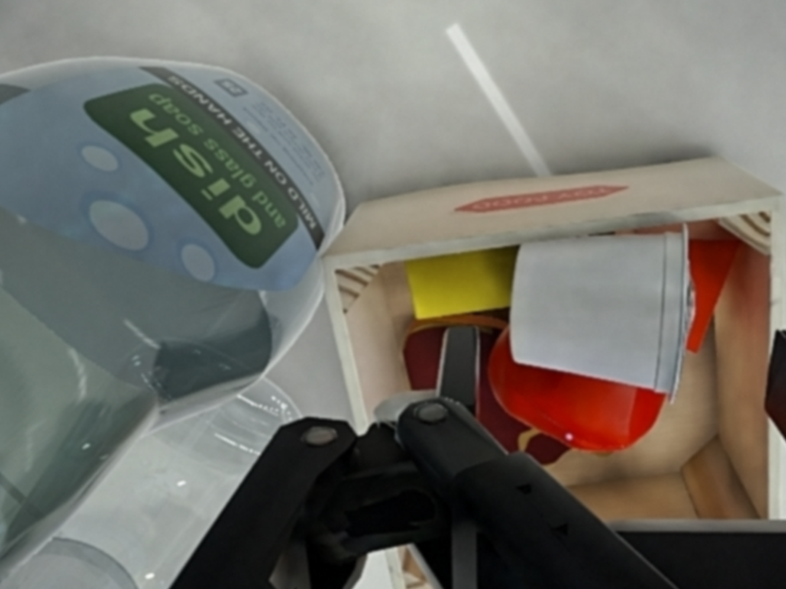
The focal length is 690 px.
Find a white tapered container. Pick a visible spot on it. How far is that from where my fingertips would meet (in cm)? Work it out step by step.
Where the fingertips would meet: pixel (616, 352), depth ≈ 17.0 cm
White tapered container: pixel (630, 317), depth ≈ 17.6 cm
Ahead = object depth - fingertip depth = 17.6 - 17.0 = 0.6 cm
Right of the fingertips ≈ 0.5 cm
Down from the fingertips ≈ -0.8 cm
Distance = √(ahead² + right² + down²) = √(0.6² + 0.5² + (-0.8)²) = 1.1 cm
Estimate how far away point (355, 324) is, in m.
0.214
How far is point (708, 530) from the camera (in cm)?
9.6
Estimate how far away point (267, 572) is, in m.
0.084
